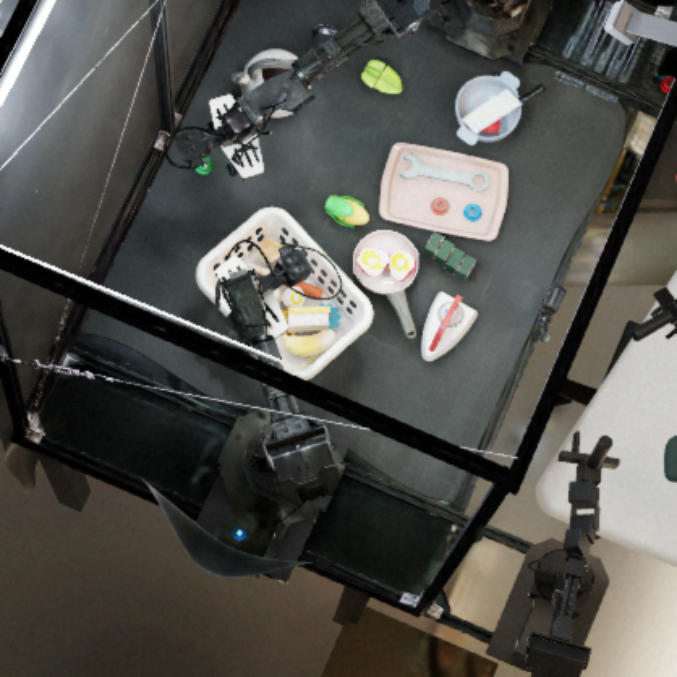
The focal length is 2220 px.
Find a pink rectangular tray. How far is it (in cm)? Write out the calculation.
Pixel: (417, 209)
Endpoints: (382, 179), (506, 204)
Size in pixels = sqrt((506 - 382)**2 + (204 - 179)**2) = 126 px
Physical size ~ 22.7 cm
Distance from the camera = focal length * physical size / size in pixels = 2220 * 22.7 / 126 = 400.0 cm
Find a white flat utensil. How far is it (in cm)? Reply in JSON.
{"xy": [486, 110], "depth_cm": 400.0}
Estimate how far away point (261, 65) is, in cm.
389.0
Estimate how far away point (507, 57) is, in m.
4.039
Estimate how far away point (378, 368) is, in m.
3.922
